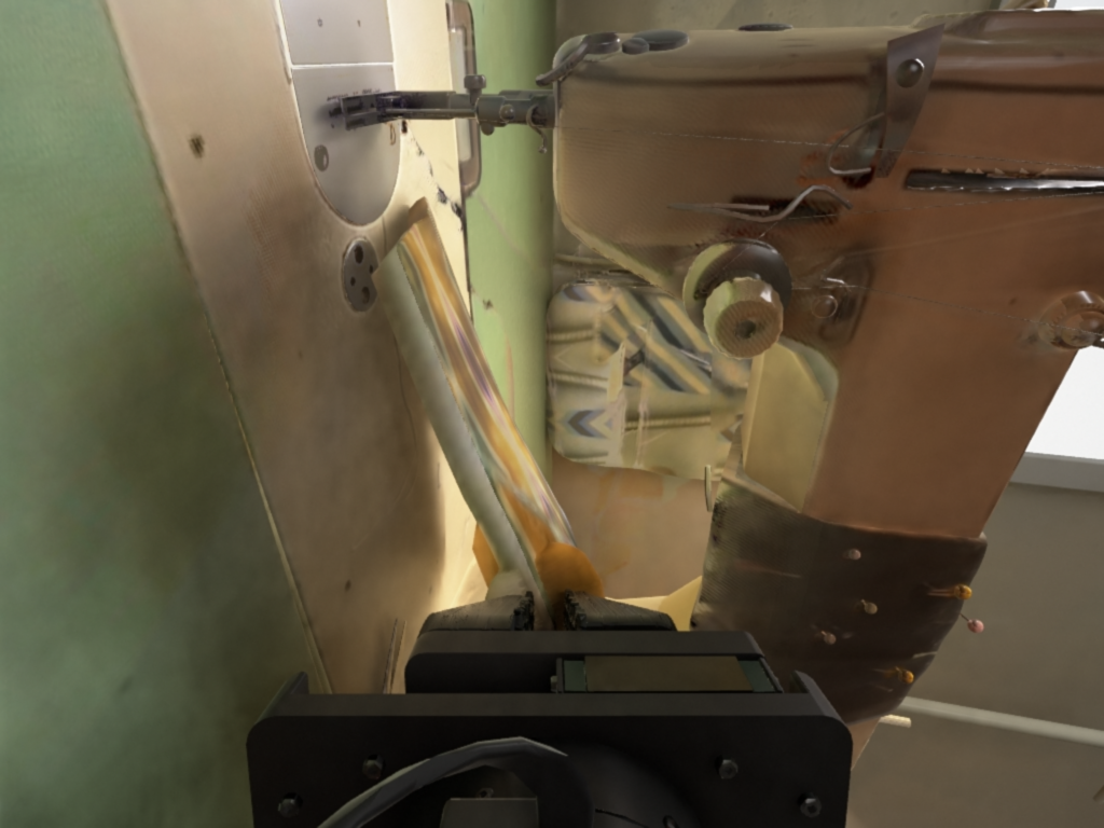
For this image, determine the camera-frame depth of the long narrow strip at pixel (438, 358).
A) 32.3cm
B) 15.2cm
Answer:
B
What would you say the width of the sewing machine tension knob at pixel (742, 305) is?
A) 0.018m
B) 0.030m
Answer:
A
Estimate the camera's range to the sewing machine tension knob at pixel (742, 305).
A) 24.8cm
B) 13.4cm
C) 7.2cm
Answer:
B
